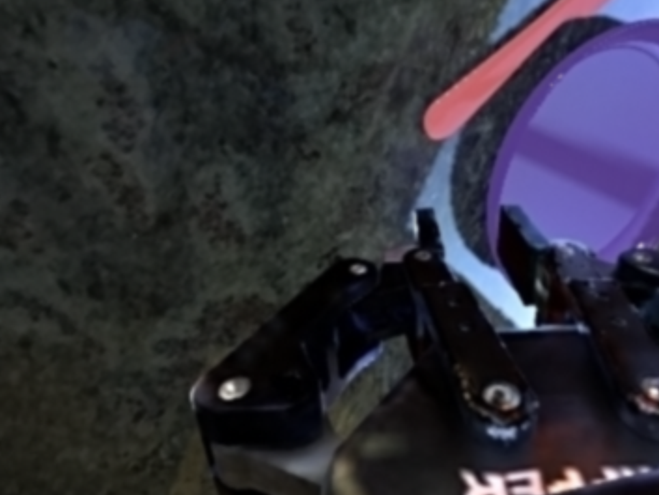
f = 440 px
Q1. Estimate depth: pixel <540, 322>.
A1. 126 mm

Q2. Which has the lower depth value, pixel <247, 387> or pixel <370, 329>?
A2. Pixel <247, 387>

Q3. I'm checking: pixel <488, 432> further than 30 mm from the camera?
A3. Yes

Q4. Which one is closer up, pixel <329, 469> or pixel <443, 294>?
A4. Pixel <329, 469>

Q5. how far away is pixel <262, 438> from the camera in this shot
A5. 82 mm

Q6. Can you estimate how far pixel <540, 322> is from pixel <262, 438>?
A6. 87 mm

